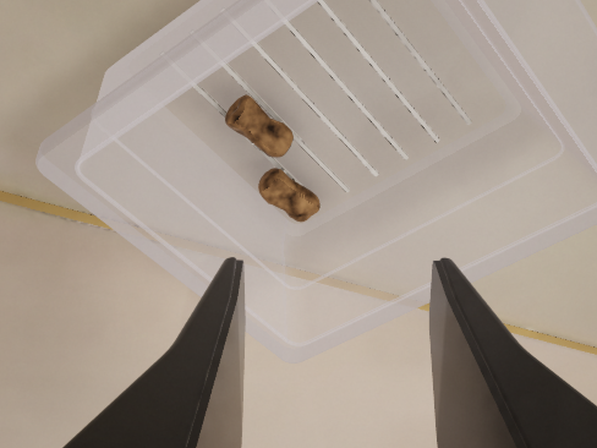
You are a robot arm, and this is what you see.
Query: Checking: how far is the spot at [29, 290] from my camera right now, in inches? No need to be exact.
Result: Roughly 11 in
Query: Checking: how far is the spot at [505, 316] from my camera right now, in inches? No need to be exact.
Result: Roughly 12 in
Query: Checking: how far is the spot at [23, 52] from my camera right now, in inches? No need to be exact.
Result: Roughly 9 in
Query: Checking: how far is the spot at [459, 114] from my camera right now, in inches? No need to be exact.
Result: Roughly 9 in
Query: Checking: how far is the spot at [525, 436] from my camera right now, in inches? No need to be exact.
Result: Roughly 4 in
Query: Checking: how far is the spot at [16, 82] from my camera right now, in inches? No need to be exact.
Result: Roughly 9 in
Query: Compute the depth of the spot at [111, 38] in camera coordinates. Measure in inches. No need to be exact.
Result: Roughly 9 in
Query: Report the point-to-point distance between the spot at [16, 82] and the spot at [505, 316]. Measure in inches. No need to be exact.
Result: Roughly 7 in
